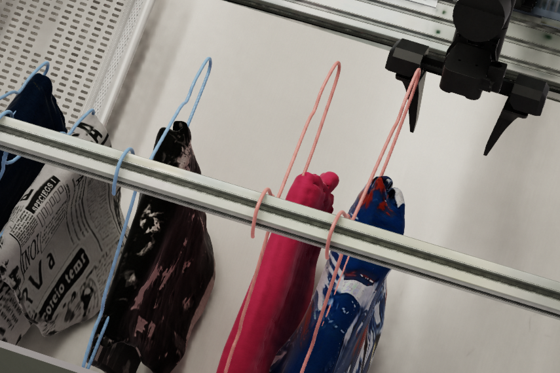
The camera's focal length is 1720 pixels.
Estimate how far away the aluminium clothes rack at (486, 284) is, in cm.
186.3
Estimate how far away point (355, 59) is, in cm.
239.5
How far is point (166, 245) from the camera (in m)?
2.039
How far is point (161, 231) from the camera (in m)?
2.005
